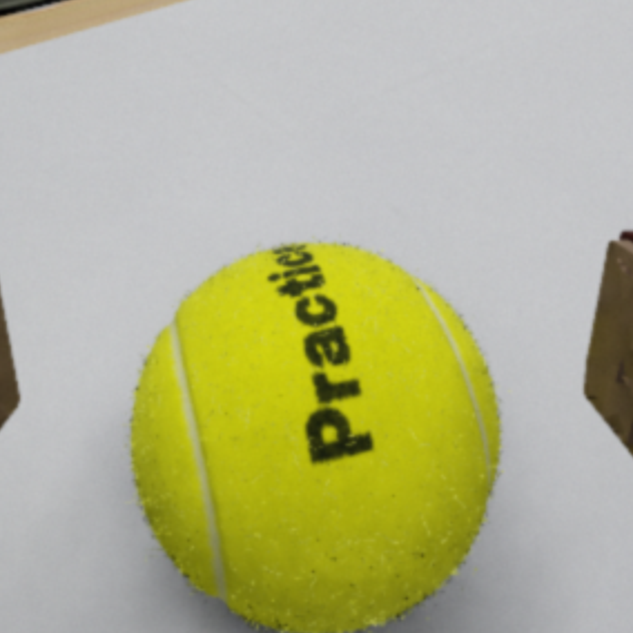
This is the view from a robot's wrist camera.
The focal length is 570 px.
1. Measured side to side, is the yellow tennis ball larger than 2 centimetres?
yes
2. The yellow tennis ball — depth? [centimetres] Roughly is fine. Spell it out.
eight centimetres
